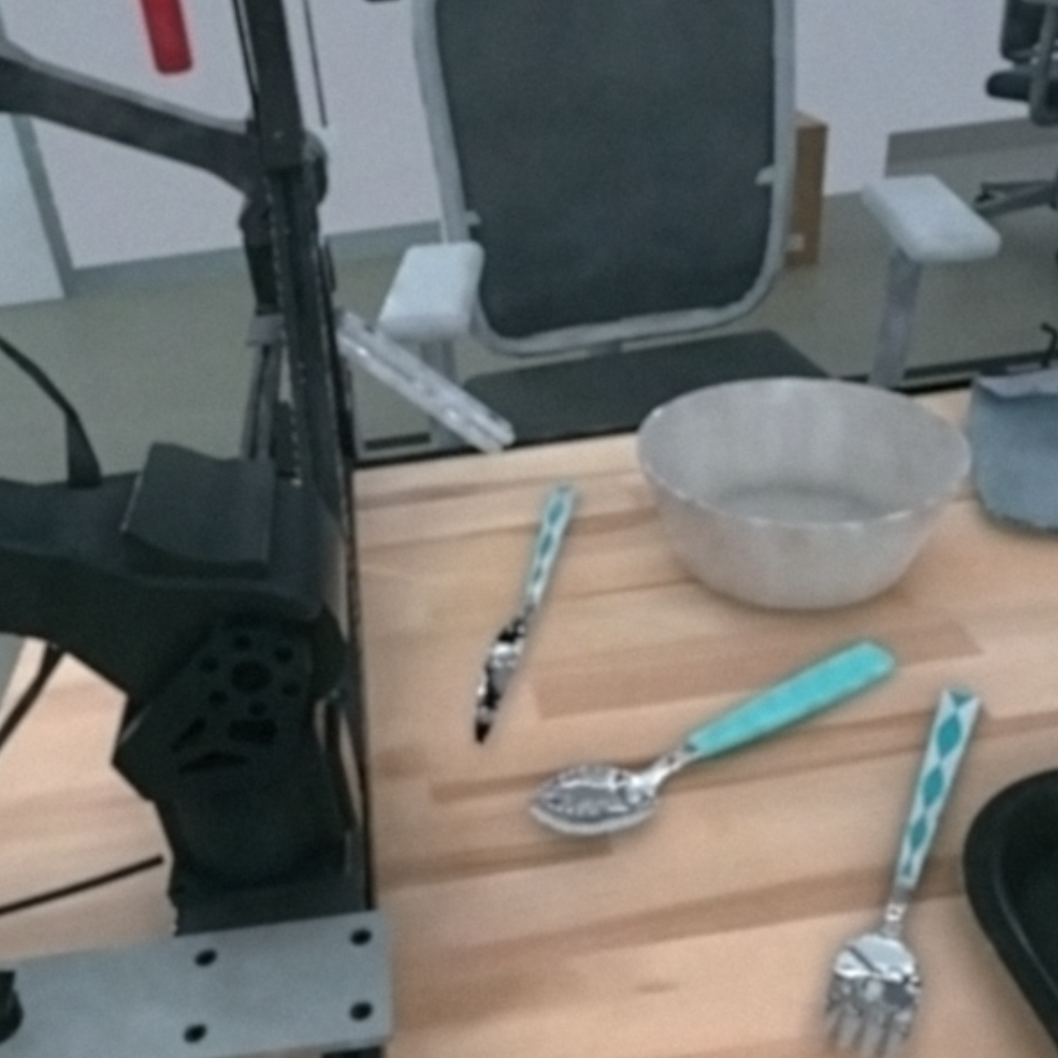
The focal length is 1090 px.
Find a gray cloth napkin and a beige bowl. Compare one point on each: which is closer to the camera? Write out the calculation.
Gray cloth napkin: pixel (1055, 468), depth ≈ 65.0 cm
Beige bowl: pixel (817, 526), depth ≈ 50.8 cm
Comparison: 50.8 < 65.0
Closer: beige bowl
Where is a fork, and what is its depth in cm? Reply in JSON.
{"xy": [855, 967], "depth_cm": 38.2}
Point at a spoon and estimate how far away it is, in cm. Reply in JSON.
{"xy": [571, 808], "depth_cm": 45.2}
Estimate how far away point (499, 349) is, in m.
1.539
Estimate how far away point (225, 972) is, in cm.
37.8
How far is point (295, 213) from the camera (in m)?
0.573
